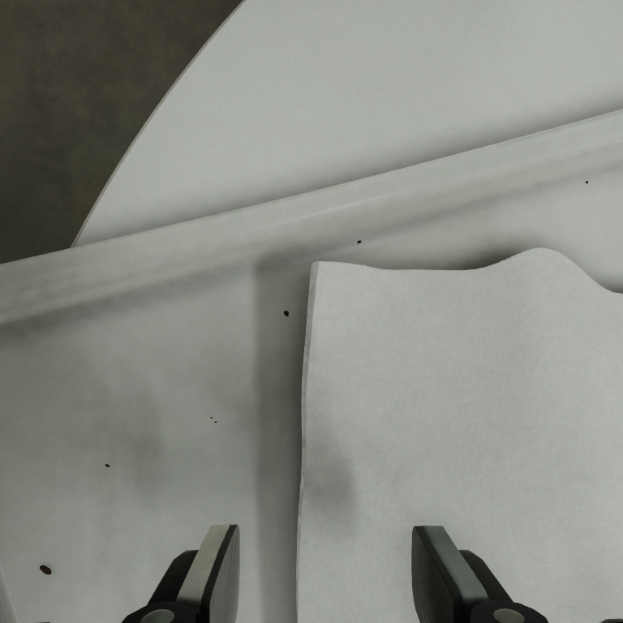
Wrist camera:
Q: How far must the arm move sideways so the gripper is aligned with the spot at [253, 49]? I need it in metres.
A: left 0.026 m
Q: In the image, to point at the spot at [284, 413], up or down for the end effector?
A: up
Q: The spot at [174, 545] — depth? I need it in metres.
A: 0.176 m
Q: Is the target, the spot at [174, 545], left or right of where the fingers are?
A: left
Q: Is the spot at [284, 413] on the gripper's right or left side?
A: left
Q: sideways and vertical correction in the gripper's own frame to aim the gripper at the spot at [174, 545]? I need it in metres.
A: left 0.052 m and down 0.017 m
